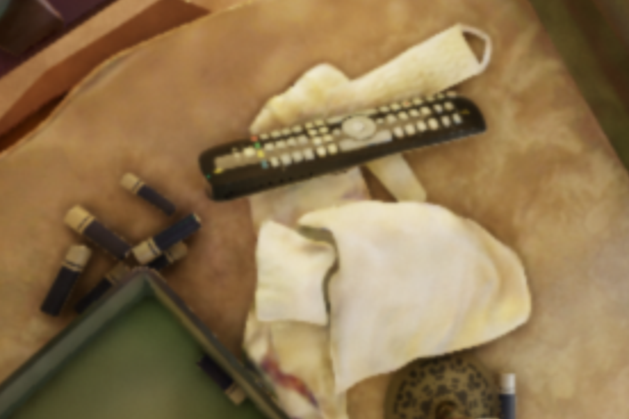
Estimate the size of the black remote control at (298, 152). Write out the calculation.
Physical span ≈ 21.7 cm
Edge pixels: (203, 177), (477, 107)
Span in pixels = sqrt((477 - 203)^2 + (177 - 107)^2) = 283 px
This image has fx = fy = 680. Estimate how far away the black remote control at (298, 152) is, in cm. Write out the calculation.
Depth = focal length * physical span / span in pixels = 680 * 21.7 / 283 = 52.1 cm
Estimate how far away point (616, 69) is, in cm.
86.7
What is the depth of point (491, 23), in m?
0.586
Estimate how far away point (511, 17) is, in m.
0.591
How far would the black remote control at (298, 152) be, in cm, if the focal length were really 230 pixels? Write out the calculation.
Depth = focal length * physical span / span in pixels = 230 * 21.7 / 283 = 17.6 cm
